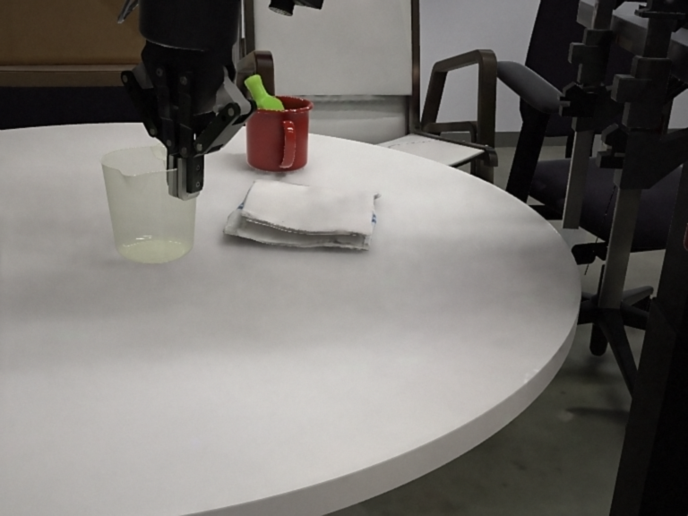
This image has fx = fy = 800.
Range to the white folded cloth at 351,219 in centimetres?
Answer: around 81.1 cm
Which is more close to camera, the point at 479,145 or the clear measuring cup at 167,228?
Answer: the clear measuring cup at 167,228
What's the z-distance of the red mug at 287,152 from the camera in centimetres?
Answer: around 97.1 cm
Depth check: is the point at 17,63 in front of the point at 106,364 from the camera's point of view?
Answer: nope
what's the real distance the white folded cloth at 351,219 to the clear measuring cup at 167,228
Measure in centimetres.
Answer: around 21.3 cm
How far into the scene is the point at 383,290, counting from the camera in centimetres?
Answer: around 70.0 cm
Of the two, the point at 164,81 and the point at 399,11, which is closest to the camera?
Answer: the point at 164,81
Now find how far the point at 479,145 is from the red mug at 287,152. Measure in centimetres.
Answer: around 84.5 cm
